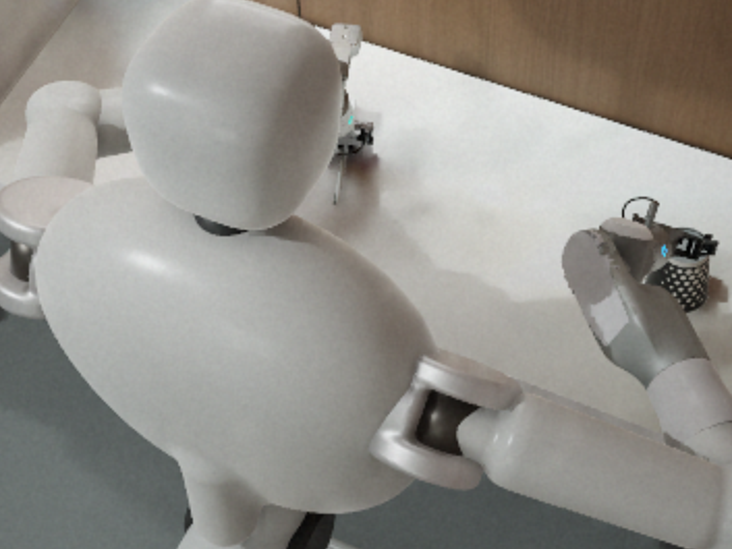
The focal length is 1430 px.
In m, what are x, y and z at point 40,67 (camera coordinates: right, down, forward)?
(-0.506, -0.323, 2.232)

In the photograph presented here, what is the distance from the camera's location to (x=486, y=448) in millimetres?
1320

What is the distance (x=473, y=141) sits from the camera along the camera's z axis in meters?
2.110

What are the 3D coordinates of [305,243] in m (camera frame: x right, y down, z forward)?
(-0.054, -0.028, 1.297)

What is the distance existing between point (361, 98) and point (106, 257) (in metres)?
0.924

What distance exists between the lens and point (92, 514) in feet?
8.143

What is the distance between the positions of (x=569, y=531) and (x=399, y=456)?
1205mm

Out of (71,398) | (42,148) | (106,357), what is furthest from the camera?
(71,398)

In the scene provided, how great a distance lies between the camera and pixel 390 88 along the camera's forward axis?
218.8 cm

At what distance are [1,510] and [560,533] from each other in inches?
37.59

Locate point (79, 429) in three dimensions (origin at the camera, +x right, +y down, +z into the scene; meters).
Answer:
(-0.510, 0.276, 2.593)

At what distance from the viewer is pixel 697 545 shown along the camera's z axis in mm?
1322

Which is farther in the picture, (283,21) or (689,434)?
(689,434)

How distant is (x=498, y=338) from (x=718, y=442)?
54.7 centimetres

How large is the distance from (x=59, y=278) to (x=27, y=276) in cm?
12.3

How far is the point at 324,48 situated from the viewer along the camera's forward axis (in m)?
1.215

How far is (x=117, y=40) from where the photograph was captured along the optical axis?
226.9cm

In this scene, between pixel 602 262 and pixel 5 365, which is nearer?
pixel 602 262

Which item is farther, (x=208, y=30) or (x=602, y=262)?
(x=602, y=262)

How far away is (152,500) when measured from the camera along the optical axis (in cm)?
249.7

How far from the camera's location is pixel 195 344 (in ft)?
4.244

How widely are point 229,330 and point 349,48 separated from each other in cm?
77.4

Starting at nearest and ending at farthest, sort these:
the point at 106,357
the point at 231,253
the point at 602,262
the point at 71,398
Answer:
the point at 231,253 < the point at 106,357 < the point at 602,262 < the point at 71,398
